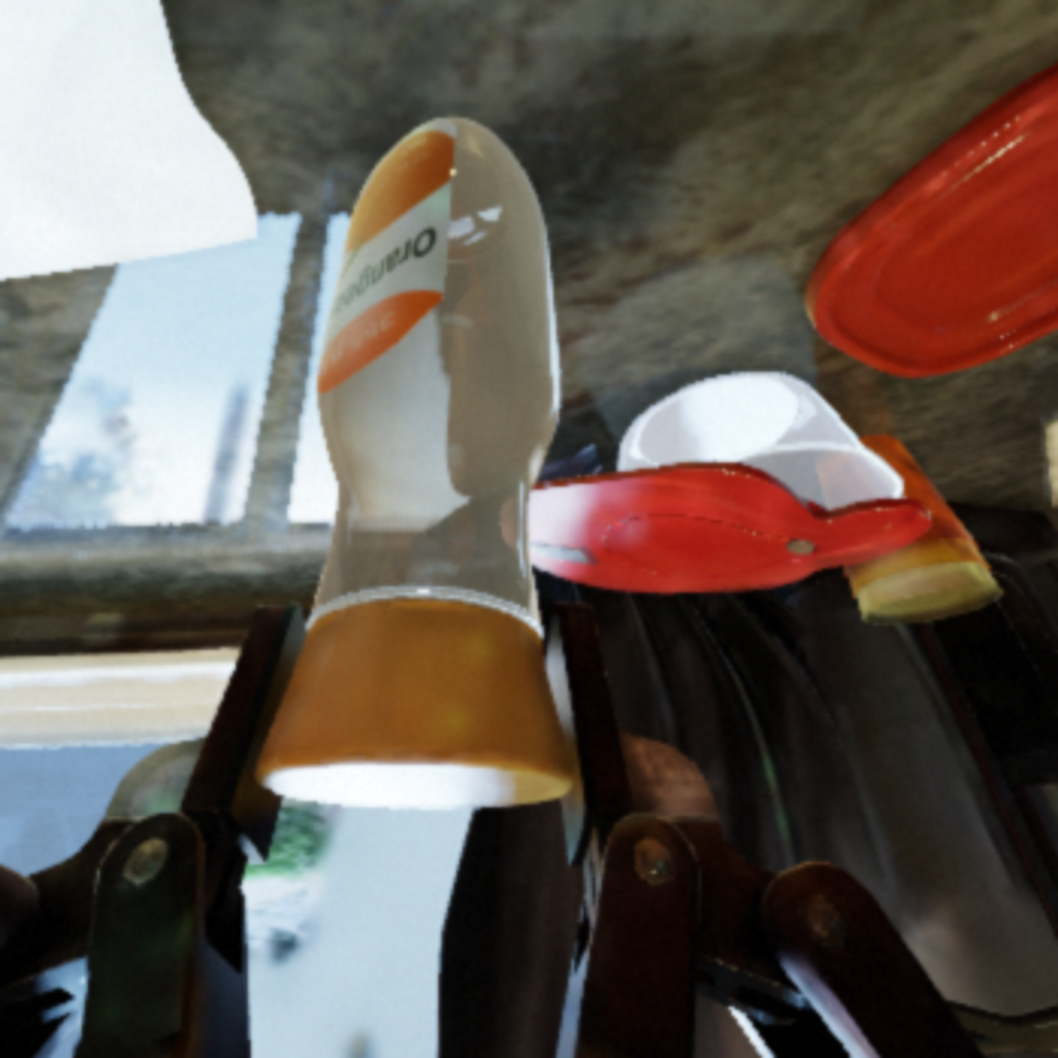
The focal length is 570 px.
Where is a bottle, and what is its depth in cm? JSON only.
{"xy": [406, 418], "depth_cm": 11.2}
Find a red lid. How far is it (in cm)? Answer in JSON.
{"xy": [1041, 225], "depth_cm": 26.6}
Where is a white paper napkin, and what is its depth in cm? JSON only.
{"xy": [22, 113], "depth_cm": 21.3}
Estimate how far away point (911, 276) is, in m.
0.29
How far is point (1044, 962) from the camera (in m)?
0.35
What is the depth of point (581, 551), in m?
0.37
